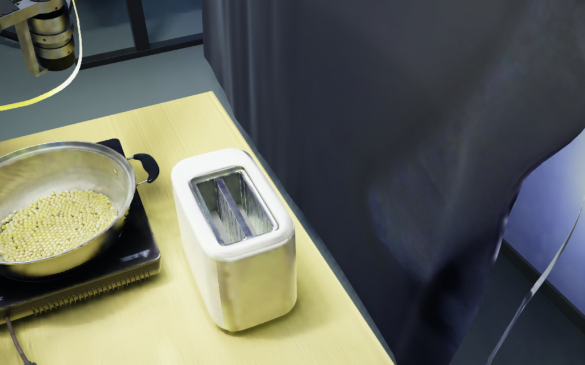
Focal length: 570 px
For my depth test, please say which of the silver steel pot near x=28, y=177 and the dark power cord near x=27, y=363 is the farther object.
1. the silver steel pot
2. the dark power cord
1
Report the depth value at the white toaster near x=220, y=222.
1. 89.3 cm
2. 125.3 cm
1
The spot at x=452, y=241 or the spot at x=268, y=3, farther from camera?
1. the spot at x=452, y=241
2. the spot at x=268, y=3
2
